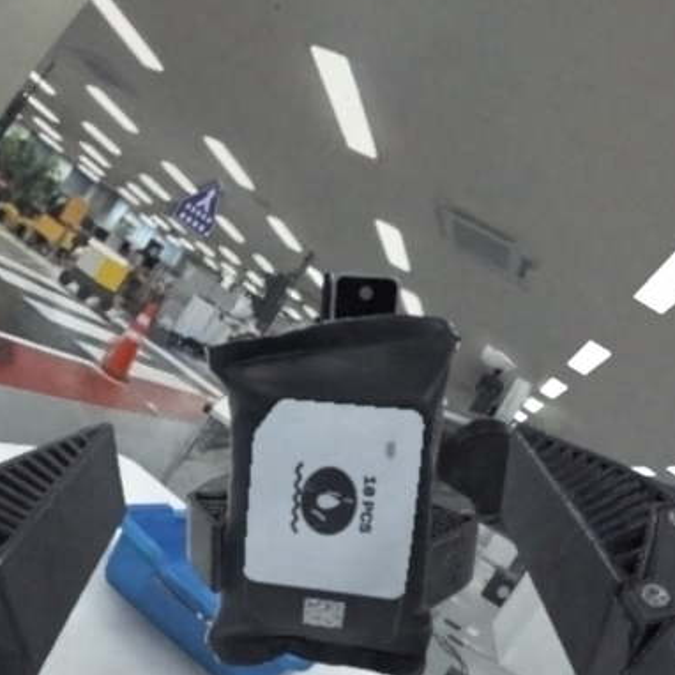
Is my end effector aligned on the black packet at (364, 430) inside 40 millimetres?
[A] Yes
[B] No

A

Is my end effector aligned on the spot at pixel (421, 629) inside 40 millimetres?
[A] Yes
[B] No

B

What planar nudge makes the fingers point straight at the spot at pixel (174, 637)?
[A] 142 millimetres left, 324 millimetres down
[B] 142 millimetres right, 324 millimetres down
[C] 142 millimetres right, 324 millimetres up
[D] 142 millimetres left, 324 millimetres up

A

Tell me the along-axis distance from the gripper's tips to the black packet at (364, 430).
[A] 41 millimetres
[B] 71 millimetres
[C] 13 millimetres
[D] 23 millimetres

D

what depth is the spot at pixel (174, 637) at
[A] 474 millimetres
[B] 216 millimetres
[C] 45 millimetres
[D] 99 millimetres

A

